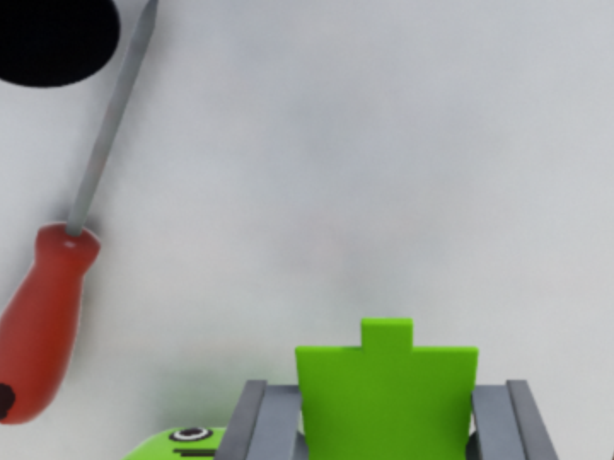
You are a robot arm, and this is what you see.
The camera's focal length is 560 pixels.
How far away does the green battery cover at x=386, y=459 sit from the point where this was shot?
4.7 inches

please estimate depth for the red screwdriver at x=52, y=314
6.8 inches

Please compute the straight-line distance between the spot at x=45, y=377 and the red screwdriver at x=52, y=314.
0.9 inches

Give me the range from the camera to the spot at x=270, y=447.
4.0 inches

Find the distance between the green battery cover at x=386, y=459 and the spot at x=522, y=408.
1.4 inches

How much distance separates the camera from the spot at x=45, y=377?
7.2 inches

Depth estimate for the spot at x=34, y=31, please.
4.2 inches

which one closer to camera, the spot at x=53, y=341 or the spot at x=522, y=408?
the spot at x=522, y=408

